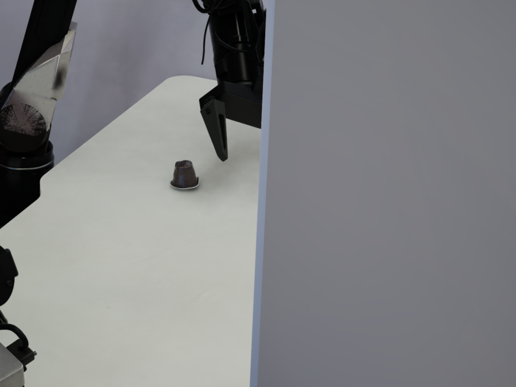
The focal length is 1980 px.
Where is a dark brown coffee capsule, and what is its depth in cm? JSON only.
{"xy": [184, 180], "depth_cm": 238.6}
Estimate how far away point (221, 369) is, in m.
2.003
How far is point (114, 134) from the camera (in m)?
2.536
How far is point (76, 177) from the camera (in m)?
2.413
